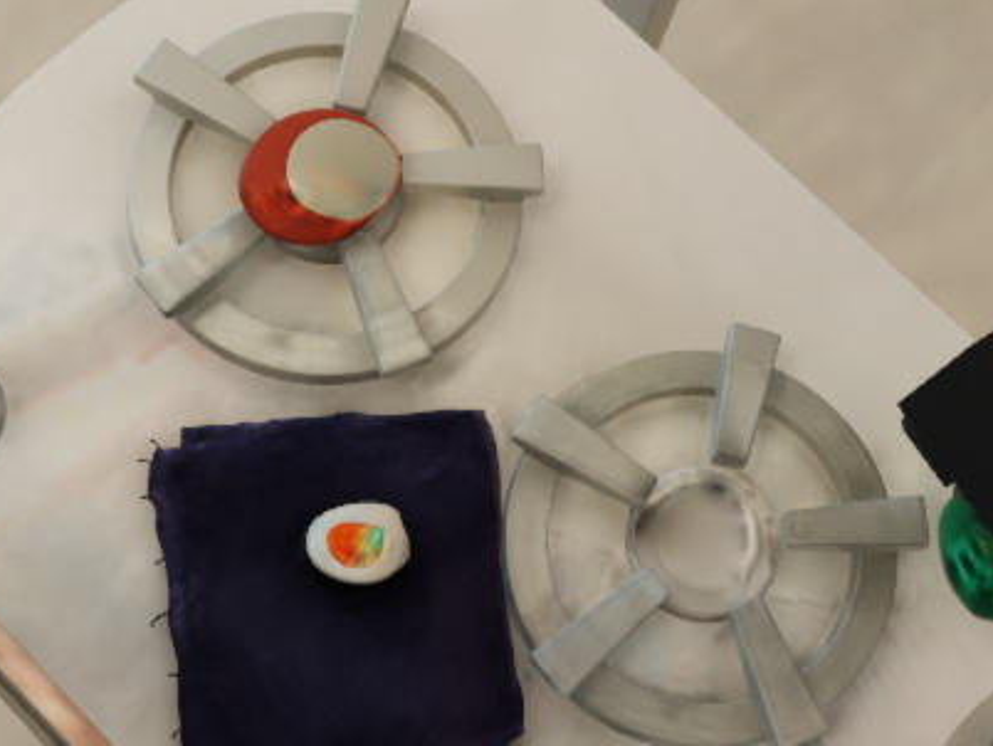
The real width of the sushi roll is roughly 3.3 centimeters.
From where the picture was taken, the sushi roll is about 55.0 centimeters away.
